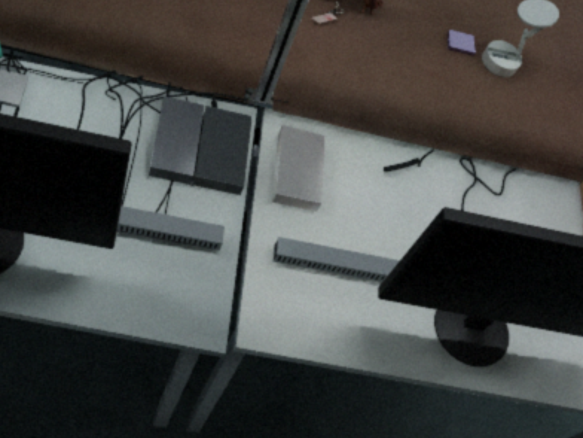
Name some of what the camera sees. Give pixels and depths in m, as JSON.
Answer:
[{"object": "white round stand", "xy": [498, 63], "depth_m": 2.469}]

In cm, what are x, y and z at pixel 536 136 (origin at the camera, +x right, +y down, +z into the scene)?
(72.6, -24.4, 239.6)

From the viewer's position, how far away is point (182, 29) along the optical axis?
7.349ft

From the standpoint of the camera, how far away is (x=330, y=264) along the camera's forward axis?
1931 millimetres

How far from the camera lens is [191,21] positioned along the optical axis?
2264 mm

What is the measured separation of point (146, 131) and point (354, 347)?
76.1 centimetres

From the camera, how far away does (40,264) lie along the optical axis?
1.764 m

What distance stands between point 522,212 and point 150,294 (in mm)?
1084

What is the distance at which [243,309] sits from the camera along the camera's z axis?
1.846 m

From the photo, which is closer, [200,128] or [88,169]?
[88,169]

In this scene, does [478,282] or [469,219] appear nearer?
[469,219]

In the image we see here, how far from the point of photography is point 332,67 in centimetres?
232.1

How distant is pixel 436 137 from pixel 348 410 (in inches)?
36.89

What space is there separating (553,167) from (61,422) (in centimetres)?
163.0

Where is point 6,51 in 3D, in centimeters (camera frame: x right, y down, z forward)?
(-106.7, -62.5, 296.5)

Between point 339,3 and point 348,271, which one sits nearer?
point 348,271

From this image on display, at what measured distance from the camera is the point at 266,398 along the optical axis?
99.49 inches

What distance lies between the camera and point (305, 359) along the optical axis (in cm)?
182.2
